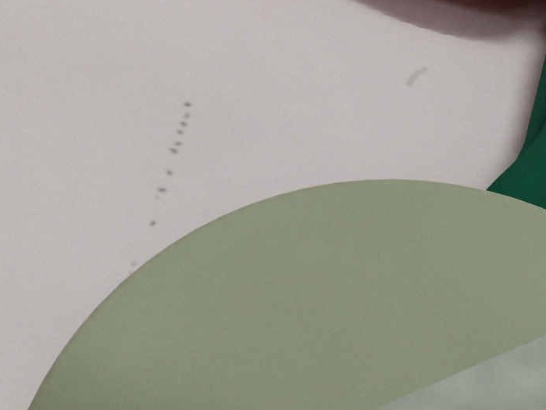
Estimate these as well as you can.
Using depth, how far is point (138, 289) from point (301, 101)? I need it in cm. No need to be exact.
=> approx 15 cm
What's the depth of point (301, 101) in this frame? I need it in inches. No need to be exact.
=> The camera is 10 in from point (301, 101).
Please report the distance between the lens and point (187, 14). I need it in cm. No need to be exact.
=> Estimated at 27 cm.
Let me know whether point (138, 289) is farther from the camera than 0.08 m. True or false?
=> true
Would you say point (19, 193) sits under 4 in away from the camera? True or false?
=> false
